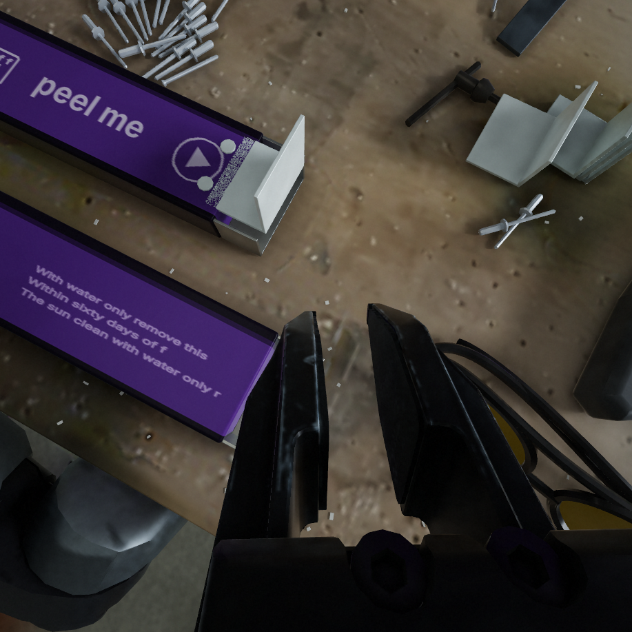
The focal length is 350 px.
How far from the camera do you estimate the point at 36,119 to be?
0.583ft

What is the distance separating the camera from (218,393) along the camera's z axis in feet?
0.511

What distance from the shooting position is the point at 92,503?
0.235m

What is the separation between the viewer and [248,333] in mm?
161

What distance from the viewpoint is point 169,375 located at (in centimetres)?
15.6

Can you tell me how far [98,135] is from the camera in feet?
0.582

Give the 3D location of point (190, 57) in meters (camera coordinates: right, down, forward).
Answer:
(-0.074, -0.152, 0.209)

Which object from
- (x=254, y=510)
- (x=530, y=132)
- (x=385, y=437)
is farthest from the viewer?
(x=530, y=132)

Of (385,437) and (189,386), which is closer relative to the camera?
(385,437)

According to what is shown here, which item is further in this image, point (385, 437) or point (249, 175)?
point (249, 175)

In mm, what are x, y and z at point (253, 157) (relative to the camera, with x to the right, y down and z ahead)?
(-32, -80, 178)

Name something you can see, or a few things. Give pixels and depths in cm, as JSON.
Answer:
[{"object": "long purple beam", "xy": [93, 131], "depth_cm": 17.8}, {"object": "angle bracket", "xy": [510, 153], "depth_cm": 20.3}, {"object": "black glasses", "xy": [608, 504], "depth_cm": 14.3}]

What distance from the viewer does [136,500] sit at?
9.79 inches

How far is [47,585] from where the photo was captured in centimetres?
22.0

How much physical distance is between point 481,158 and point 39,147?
24.5 cm

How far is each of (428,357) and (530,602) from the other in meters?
0.046

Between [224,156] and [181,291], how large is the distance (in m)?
0.073

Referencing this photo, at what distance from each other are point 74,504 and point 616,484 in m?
0.306
